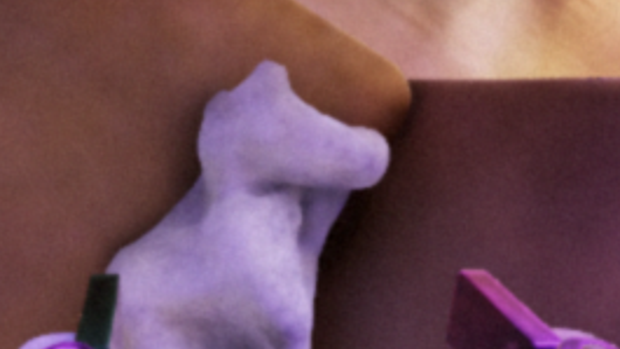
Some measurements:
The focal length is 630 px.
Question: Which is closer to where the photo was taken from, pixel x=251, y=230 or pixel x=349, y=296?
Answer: Pixel x=251, y=230

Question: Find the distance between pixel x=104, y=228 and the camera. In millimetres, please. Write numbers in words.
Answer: Two hundred ninety-eight millimetres

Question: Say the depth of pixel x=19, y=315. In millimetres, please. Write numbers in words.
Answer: Two hundred eighty-five millimetres

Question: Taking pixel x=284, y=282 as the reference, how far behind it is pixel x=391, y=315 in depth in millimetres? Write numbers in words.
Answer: Thirty-eight millimetres

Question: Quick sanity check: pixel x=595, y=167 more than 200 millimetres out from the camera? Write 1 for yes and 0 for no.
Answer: 1

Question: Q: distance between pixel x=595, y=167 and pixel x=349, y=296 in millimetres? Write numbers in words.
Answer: One hundred thirty-one millimetres

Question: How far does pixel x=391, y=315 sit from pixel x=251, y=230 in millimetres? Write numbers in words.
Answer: Seventy-eight millimetres

